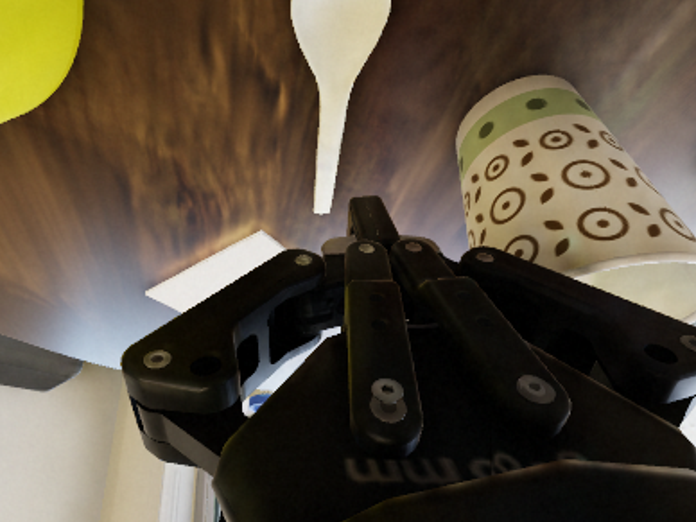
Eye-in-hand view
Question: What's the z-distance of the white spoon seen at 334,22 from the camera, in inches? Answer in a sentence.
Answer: The white spoon seen at 334,22 sits about 7.4 inches away.

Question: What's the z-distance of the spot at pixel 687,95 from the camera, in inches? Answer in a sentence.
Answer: The spot at pixel 687,95 sits about 9.6 inches away.

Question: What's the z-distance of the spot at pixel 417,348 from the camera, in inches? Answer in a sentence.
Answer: The spot at pixel 417,348 sits about 3.6 inches away.

